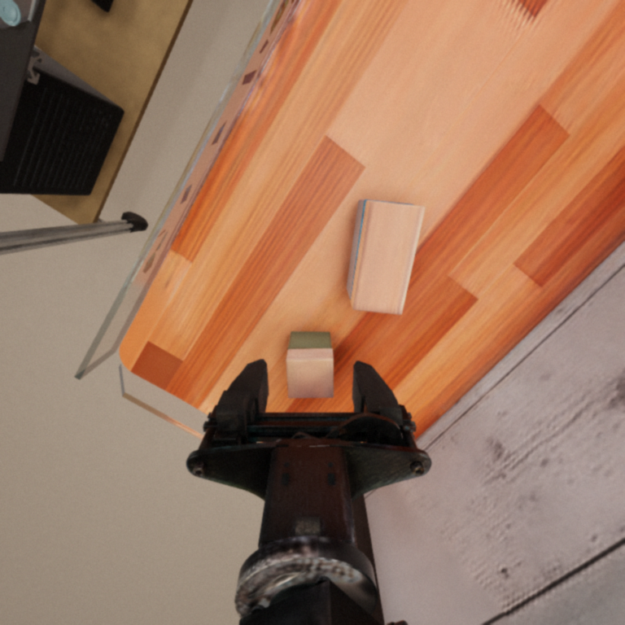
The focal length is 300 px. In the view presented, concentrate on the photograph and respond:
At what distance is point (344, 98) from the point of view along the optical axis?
0.177m

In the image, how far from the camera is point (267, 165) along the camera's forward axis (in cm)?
19.0

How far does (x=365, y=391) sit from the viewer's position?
0.504ft

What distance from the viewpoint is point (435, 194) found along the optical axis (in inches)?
7.67

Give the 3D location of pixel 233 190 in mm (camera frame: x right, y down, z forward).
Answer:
(-50, -79, 195)

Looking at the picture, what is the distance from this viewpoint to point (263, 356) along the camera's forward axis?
237 mm

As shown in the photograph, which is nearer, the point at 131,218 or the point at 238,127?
the point at 238,127

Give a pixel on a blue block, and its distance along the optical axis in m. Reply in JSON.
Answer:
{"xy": [360, 208], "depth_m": 0.184}

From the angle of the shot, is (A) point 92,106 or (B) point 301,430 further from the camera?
(A) point 92,106

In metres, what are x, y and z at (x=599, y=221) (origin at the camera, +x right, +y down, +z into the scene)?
(0.188, -0.060, 0.199)

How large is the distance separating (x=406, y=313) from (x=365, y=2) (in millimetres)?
182

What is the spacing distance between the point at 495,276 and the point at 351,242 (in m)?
0.104

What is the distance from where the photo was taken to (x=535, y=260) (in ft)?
0.685

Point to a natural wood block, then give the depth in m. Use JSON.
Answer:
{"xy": [393, 265], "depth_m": 0.167}

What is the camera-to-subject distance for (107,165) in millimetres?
526

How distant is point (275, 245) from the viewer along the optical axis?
0.207 metres

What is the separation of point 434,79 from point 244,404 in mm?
205

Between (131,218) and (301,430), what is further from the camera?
(131,218)

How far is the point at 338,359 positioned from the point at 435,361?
2.97 inches
